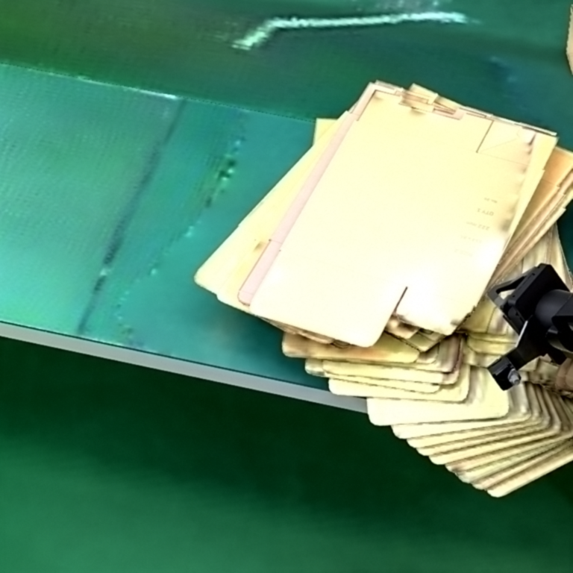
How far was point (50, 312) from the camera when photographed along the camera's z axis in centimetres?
273.7

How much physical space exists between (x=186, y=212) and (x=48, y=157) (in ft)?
0.659

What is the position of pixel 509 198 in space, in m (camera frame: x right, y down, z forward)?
(0.265, -0.104, 2.702)

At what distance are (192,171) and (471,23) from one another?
0.448 m

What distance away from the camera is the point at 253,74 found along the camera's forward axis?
9.782 ft

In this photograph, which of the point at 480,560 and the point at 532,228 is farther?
the point at 480,560

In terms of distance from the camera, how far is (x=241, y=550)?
132.58 inches

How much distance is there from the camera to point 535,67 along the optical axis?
298.2 centimetres

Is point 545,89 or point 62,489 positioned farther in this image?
point 62,489

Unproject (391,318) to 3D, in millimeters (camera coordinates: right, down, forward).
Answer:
(120, 37, 2617)

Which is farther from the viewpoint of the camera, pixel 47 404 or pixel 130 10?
pixel 47 404

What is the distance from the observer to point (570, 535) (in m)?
3.377

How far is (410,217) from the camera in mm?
2700

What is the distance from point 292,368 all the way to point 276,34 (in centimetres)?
55.5

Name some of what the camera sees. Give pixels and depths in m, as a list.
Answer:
- flat folded box [522,244]: 2.691 m
- flattened box [425,196]: 2.718 m

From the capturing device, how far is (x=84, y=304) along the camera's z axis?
9.002 ft

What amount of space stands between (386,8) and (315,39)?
11.2cm

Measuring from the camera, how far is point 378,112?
2813 mm
